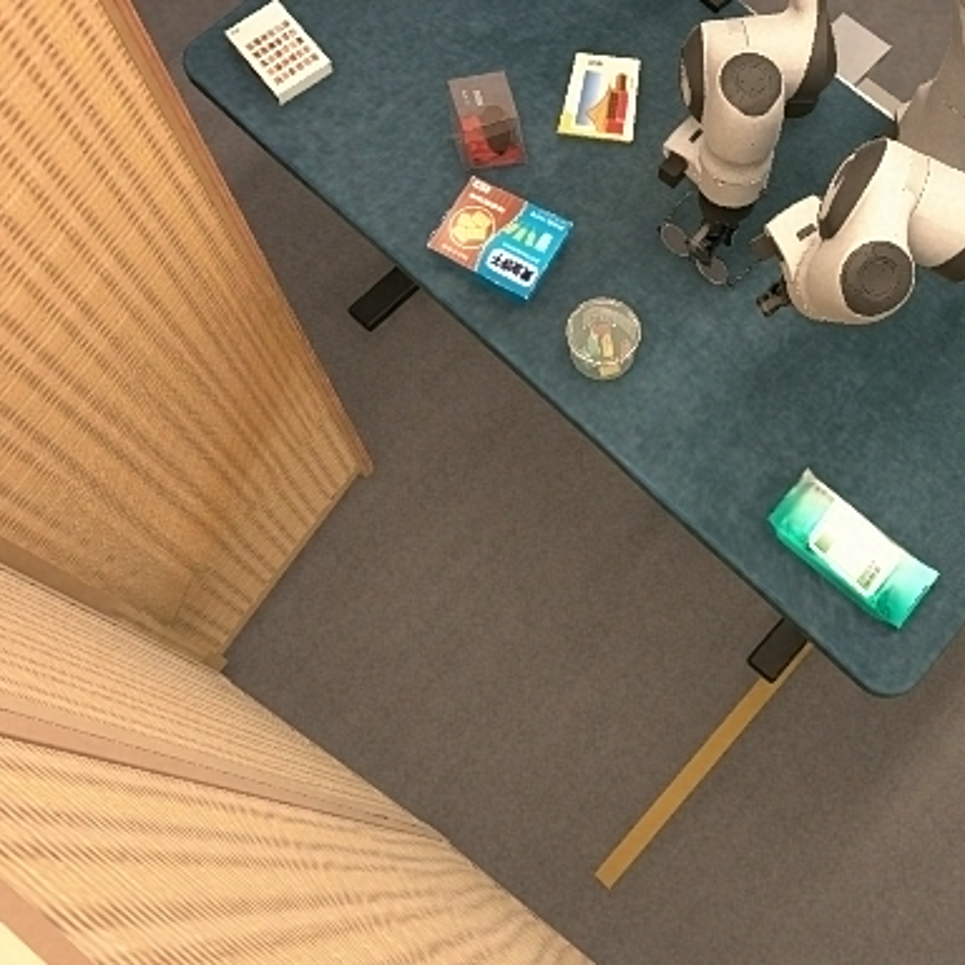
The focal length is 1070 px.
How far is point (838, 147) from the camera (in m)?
1.627
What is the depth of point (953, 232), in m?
1.030
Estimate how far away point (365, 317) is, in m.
2.290
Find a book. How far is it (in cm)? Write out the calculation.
Pixel: (611, 109)
Endpoints: (568, 93), (635, 101)
Span in pixels = sqrt((635 - 568)**2 + (101 - 93)**2) = 67 px
True span ~ 10.2 cm
Distance = focal length * true span / span in pixels = 1070 * 10.2 / 67 = 162.9 cm
